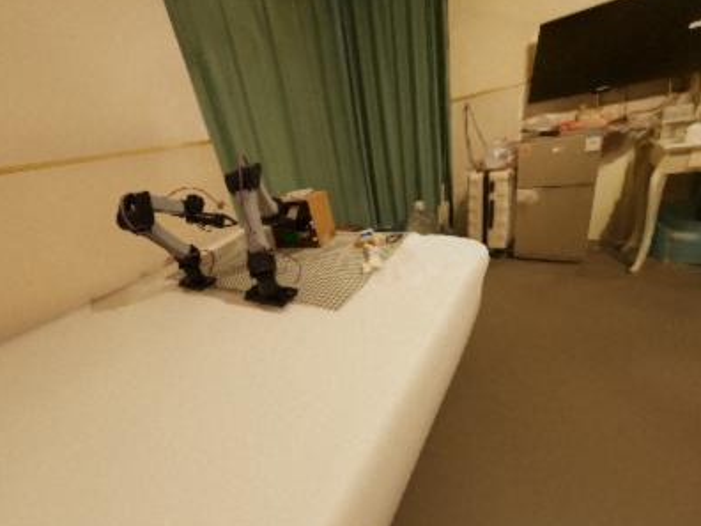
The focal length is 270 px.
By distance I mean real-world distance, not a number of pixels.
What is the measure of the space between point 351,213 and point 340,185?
34.2cm

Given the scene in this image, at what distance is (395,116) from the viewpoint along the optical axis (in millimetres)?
2653

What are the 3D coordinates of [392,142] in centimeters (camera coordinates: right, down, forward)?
(41.6, -122.9, 279.0)

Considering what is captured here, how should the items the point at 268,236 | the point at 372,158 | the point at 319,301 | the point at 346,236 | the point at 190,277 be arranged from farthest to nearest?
the point at 372,158 > the point at 268,236 > the point at 346,236 > the point at 190,277 > the point at 319,301

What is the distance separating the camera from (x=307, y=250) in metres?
1.288

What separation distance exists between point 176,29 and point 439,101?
1.980m

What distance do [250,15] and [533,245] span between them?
2.534 m

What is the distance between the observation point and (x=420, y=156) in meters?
2.637

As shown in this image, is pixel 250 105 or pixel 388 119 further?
pixel 388 119

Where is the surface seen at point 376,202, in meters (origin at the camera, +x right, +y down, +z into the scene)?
(0.286, -0.693, 3.123)

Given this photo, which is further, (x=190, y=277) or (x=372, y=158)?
(x=372, y=158)

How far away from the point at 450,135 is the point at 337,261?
6.396ft

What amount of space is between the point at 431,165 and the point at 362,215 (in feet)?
2.930

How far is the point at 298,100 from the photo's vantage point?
2.282 m

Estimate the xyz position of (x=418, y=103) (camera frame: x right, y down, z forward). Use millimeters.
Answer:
(600, -1421, 2452)

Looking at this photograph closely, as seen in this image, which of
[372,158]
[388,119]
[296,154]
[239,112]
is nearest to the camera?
[239,112]

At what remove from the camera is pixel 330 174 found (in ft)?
9.058

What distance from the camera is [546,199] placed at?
6.152 ft

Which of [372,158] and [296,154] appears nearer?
[296,154]

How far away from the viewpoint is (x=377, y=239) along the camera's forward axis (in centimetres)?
115.6

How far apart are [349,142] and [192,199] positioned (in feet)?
6.740

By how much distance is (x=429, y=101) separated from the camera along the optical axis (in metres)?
2.484

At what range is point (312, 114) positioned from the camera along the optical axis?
8.274ft
